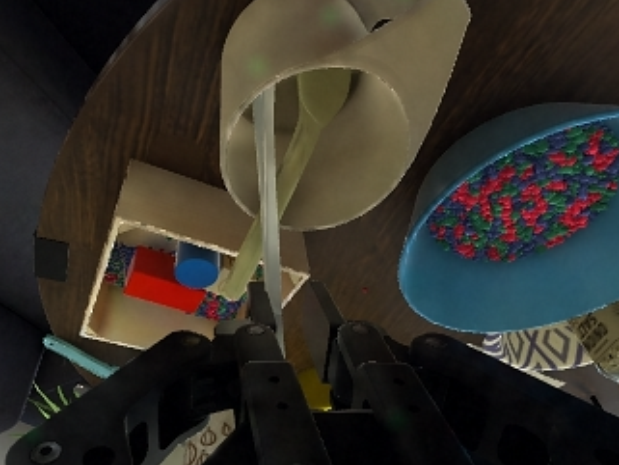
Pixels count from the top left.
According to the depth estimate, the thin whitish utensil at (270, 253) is 0.167 metres from the camera.
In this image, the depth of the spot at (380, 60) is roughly 0.176 metres.
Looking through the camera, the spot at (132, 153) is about 0.287 metres away.
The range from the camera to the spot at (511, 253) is 0.378 metres.
